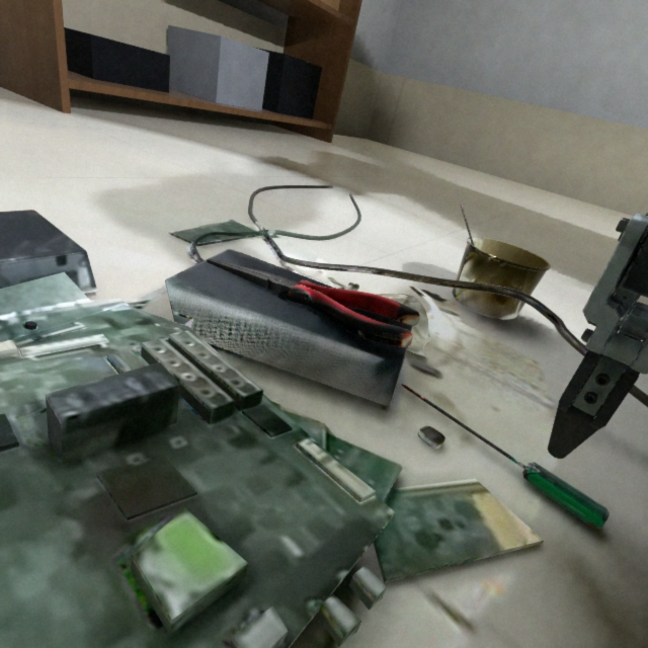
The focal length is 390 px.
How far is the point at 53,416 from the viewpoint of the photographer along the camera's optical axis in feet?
0.477

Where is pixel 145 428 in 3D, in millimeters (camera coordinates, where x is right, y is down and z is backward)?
(-76, 45, -168)

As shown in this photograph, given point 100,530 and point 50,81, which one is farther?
point 50,81

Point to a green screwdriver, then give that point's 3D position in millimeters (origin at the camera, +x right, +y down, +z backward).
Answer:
(599,515), at (144, 100, -205)

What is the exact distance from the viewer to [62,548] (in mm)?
120

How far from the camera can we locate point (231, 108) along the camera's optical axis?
1.363 metres

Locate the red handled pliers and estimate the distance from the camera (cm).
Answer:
(354,322), 25.0 cm

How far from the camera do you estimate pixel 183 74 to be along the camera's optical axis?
4.679 feet

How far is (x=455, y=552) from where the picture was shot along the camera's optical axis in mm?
177

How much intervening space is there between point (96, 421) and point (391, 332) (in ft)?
0.535

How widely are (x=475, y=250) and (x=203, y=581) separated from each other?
394mm

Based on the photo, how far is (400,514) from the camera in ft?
0.617

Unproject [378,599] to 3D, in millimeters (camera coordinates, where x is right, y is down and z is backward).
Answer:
(17, 88, -126)

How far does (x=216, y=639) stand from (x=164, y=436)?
8.3cm

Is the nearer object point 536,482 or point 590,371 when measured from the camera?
point 590,371

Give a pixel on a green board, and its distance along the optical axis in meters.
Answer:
[469, 517], 0.195 meters

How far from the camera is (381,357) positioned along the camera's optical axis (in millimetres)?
245

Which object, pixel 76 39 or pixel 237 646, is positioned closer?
pixel 237 646

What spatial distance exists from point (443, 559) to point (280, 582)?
84 millimetres

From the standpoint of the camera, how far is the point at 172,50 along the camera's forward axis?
56.00 inches
